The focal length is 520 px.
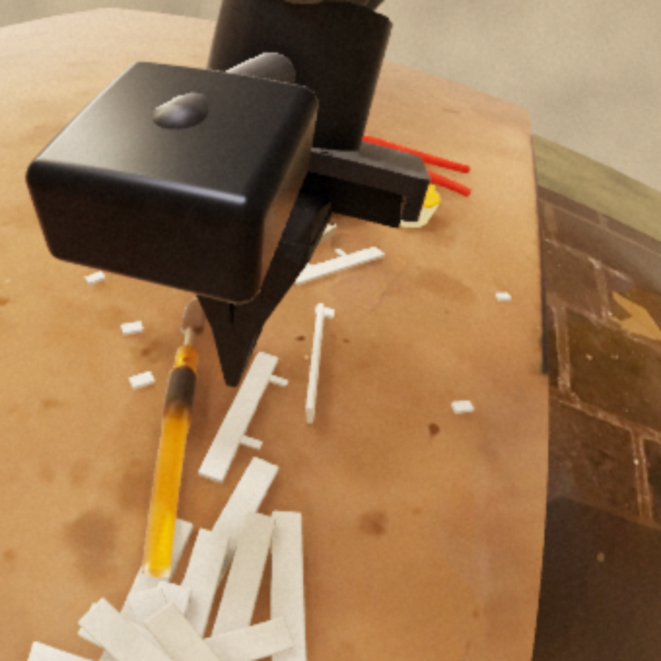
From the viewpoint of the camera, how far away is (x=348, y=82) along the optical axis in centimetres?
14.1

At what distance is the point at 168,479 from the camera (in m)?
0.204

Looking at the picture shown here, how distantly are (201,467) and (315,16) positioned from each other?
0.183 meters

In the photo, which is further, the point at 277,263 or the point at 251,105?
the point at 277,263

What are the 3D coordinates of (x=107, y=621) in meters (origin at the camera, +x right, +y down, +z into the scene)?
(-0.072, 0.092, 0.137)

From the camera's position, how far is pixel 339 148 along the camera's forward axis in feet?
0.501

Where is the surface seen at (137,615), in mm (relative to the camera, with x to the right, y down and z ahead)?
(-65, 95, 148)

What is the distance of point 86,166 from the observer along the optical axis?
2.79 inches

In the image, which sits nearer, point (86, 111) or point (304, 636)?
point (86, 111)

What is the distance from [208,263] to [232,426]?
17.5 centimetres

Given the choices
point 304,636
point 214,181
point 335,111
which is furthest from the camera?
point 304,636

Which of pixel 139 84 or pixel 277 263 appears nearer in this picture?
pixel 139 84

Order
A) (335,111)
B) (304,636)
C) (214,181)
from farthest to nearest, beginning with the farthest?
1. (304,636)
2. (335,111)
3. (214,181)

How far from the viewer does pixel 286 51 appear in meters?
0.131

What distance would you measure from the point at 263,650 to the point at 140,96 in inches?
6.84

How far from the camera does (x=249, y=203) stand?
71mm

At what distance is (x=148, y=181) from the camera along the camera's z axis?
0.231 feet

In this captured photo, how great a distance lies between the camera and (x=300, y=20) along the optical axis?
0.418 feet

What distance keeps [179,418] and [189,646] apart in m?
0.108

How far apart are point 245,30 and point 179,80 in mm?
58

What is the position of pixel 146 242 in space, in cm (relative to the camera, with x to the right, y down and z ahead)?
(-2.9, -1.4, 7.7)

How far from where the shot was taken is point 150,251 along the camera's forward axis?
79mm
